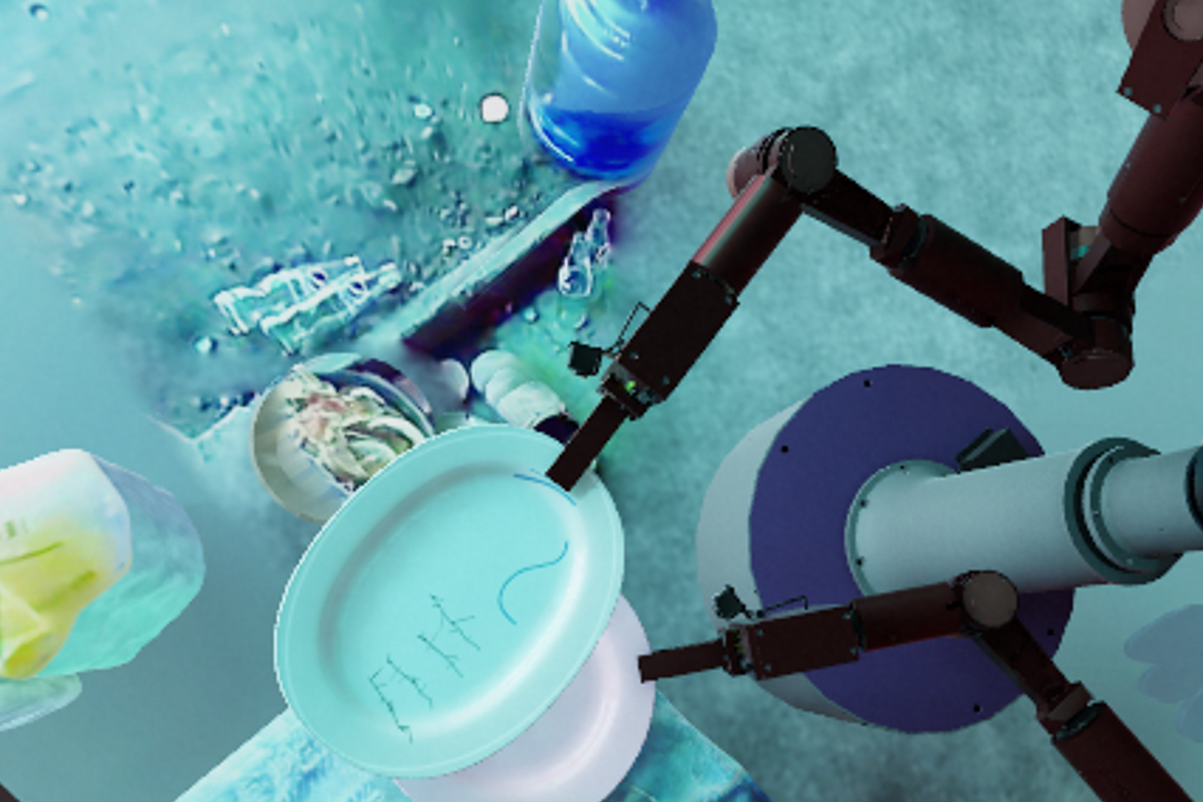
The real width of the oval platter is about 9.3 in.
